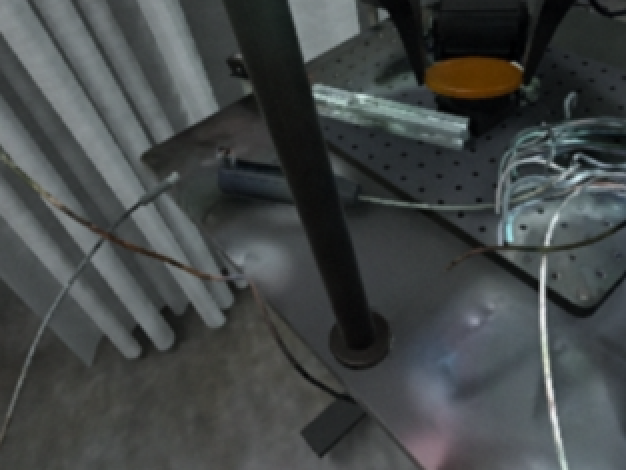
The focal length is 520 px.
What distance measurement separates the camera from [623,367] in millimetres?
365

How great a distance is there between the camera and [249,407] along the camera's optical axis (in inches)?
52.39

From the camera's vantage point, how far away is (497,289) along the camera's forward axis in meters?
0.430

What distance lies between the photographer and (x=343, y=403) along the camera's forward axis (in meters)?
1.195

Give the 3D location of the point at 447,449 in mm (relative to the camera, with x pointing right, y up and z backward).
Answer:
(94, -148, -360)

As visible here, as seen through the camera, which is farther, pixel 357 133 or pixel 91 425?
pixel 91 425

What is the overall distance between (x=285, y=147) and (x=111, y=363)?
4.564 feet

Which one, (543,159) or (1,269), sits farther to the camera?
(1,269)

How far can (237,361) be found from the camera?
141.9 cm

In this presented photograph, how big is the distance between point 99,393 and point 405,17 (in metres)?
1.385

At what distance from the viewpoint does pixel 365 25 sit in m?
1.333

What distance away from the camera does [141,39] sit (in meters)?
1.068

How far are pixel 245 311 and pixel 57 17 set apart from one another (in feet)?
2.871

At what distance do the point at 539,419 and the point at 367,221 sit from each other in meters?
0.235

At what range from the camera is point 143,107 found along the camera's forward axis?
1084 millimetres

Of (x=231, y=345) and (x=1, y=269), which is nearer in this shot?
(x=1, y=269)

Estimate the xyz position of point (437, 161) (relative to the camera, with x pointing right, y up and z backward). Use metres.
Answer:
(0.129, 0.077, -0.522)
